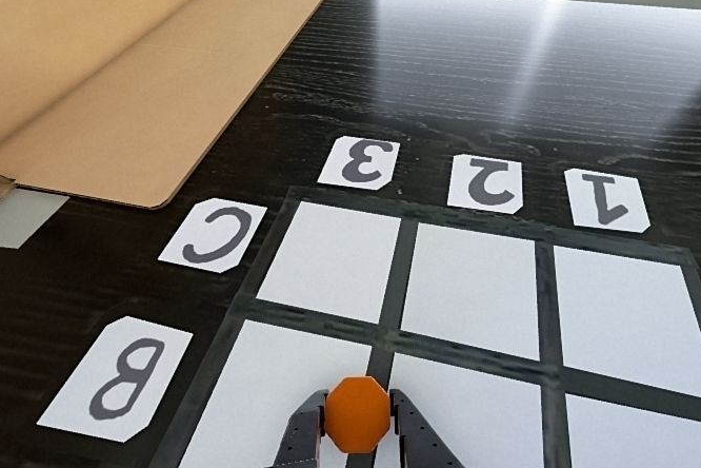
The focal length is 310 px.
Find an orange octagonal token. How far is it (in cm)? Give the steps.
Location: (365, 420)
Endpoints: (325, 414), (390, 414)
Size in the image = 390 - 325 = 65 px
Physical size ≈ 2.9 cm
Depth = focal length × physical size / size in the image = 310 × 2.9 / 65 = 13.8 cm
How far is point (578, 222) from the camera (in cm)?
23.9
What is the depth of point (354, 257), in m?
0.225
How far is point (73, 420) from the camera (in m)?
0.172
